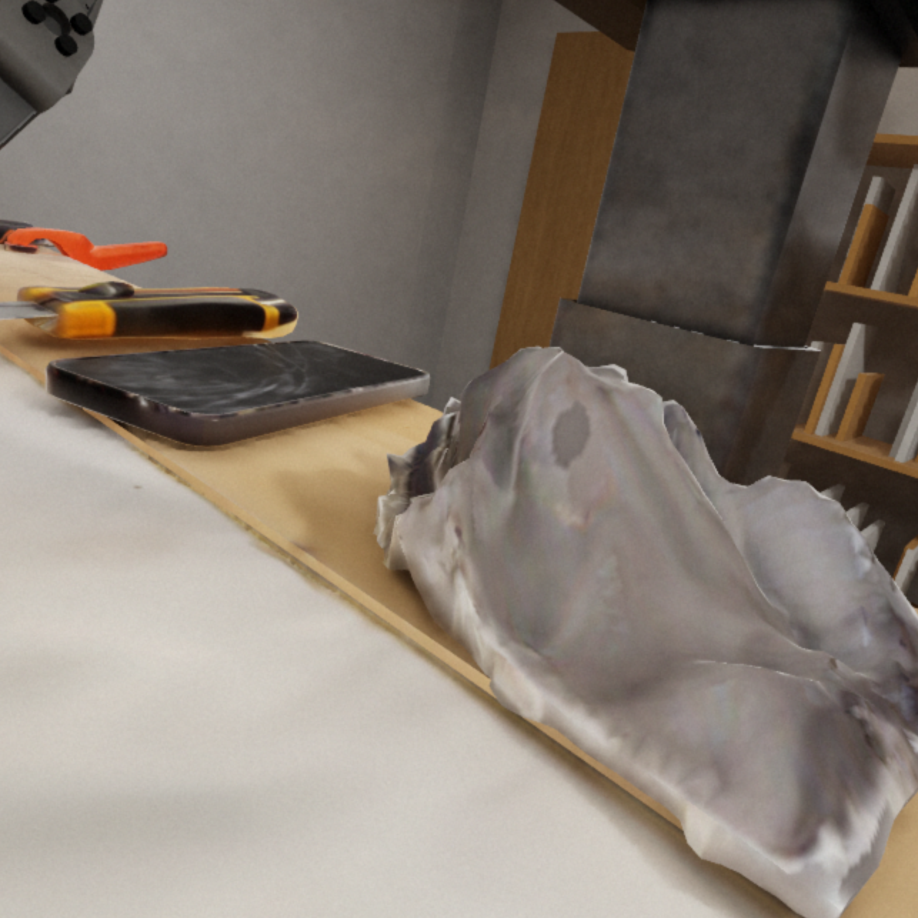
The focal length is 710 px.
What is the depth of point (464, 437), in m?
0.176
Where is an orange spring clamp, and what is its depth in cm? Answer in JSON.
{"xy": [120, 253], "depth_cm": 62.9}
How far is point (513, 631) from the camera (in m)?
0.146
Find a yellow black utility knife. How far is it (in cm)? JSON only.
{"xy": [266, 311], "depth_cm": 41.0}
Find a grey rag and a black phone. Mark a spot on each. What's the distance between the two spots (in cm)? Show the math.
Grey rag: at (588, 484), depth ≈ 15.6 cm
Black phone: at (337, 384), depth ≈ 30.1 cm
Difference across the image ≈ 9.3 cm
Depth difference = 30.1 − 15.6 = 14.5 cm
Total distance = √(difference across the image² + depth difference²) = √(9.3² + 14.5²) = 17.2 cm
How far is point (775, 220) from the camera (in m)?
0.385
